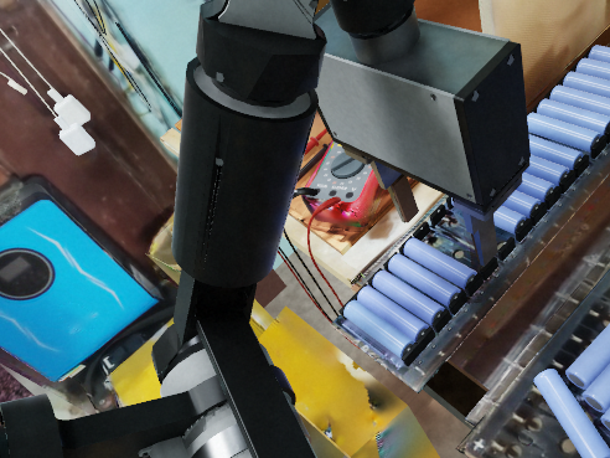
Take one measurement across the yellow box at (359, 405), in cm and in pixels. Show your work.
Actual span ≈ 11.4 cm
Endpoints: (328, 440), (380, 382)
Apparent span = √((380 - 328)² + (440 - 382)²) = 78 px
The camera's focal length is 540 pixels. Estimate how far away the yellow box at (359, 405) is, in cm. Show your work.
Distance = focal length × actual span / apparent span = 540 × 11.4 / 78 = 78.9 cm
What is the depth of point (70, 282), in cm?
112.8
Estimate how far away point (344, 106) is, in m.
0.341
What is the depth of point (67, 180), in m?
1.078
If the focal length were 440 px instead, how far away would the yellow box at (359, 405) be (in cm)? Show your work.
Distance = focal length × actual span / apparent span = 440 × 11.4 / 78 = 64.3 cm
